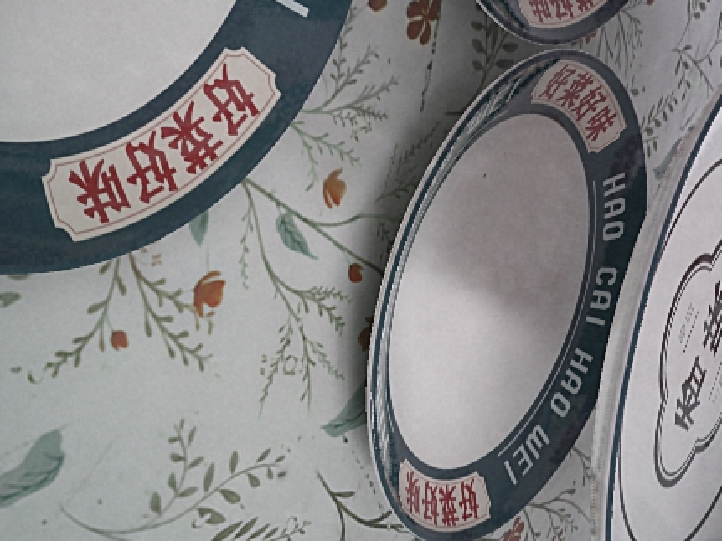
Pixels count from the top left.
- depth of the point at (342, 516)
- 0.376 m
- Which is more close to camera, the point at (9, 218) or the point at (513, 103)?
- the point at (9, 218)
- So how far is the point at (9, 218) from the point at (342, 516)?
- 0.187 m
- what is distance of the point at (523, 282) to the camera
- 0.421 m
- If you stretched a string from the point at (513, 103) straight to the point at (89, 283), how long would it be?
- 0.168 m
